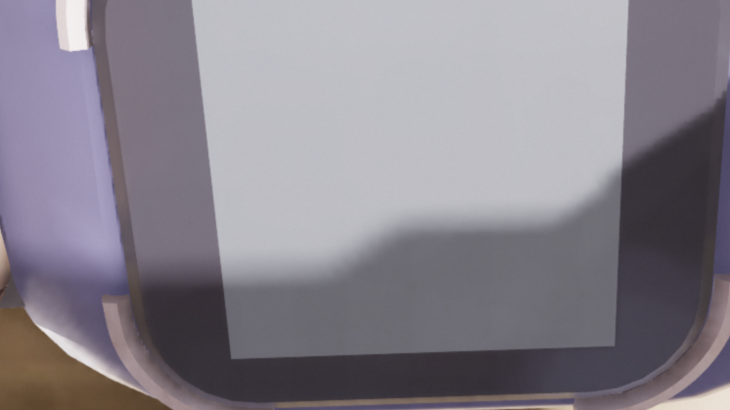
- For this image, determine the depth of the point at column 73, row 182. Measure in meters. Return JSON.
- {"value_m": 0.073}
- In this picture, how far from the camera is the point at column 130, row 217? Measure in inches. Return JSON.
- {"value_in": 2.8}
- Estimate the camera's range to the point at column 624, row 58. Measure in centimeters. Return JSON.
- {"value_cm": 6.6}
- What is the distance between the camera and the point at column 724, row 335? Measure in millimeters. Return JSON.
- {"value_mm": 74}
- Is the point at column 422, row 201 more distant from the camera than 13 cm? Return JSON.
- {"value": false}
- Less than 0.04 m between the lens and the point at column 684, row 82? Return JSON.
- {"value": false}
